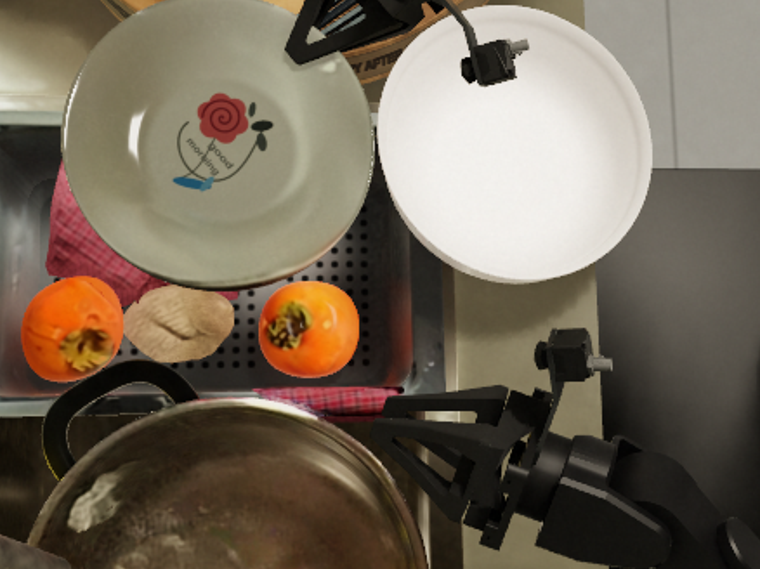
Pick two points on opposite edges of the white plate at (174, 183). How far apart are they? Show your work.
True size ≈ 19.7 cm
Edges: (61, 142), (374, 142)
Size in pixels = 374 − 61 = 313 px
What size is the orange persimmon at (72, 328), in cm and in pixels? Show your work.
True size ≈ 8.3 cm
Edges: (72, 277), (72, 381)
Size in pixels = 381 − 277 = 104 px
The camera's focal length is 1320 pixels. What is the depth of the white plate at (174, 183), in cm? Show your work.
Depth = focal length × true size ÷ size in pixels = 1320 × 19.7 ÷ 313 = 83.1 cm
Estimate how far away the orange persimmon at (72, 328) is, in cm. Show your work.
Depth = focal length × true size ÷ size in pixels = 1320 × 8.3 ÷ 104 = 105.3 cm
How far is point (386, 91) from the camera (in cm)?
98.7
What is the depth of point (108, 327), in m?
1.056
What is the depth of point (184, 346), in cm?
108.1
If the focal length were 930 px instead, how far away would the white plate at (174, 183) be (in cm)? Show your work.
Depth = focal length × true size ÷ size in pixels = 930 × 19.7 ÷ 313 = 58.5 cm
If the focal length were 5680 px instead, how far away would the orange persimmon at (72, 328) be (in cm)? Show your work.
Depth = focal length × true size ÷ size in pixels = 5680 × 8.3 ÷ 104 = 453.3 cm
